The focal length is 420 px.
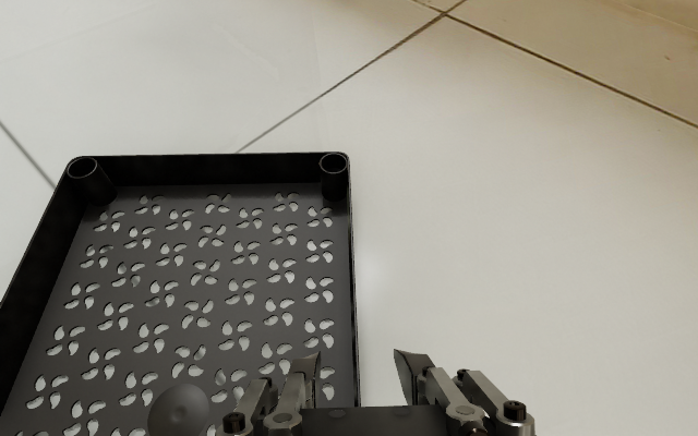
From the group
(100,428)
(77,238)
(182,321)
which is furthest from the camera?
(77,238)

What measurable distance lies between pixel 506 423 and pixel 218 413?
0.193 m

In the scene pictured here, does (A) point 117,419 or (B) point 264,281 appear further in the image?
(B) point 264,281

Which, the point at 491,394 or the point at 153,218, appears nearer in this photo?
the point at 491,394

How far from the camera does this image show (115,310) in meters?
0.286

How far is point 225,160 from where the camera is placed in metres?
0.328

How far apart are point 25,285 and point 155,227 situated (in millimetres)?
88

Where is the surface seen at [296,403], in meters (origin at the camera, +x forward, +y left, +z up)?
(0.127, 0.016, -0.057)

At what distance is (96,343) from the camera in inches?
10.71

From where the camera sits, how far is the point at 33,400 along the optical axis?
0.832 ft

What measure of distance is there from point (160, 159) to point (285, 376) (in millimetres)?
192

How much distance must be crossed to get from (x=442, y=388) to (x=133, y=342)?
22.2 cm

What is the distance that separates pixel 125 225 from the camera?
1.071ft

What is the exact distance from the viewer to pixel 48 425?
24.4 centimetres

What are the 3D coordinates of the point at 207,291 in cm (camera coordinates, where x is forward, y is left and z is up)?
(29.4, 10.0, -5.2)

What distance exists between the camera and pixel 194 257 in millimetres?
310

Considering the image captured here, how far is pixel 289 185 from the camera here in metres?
0.351
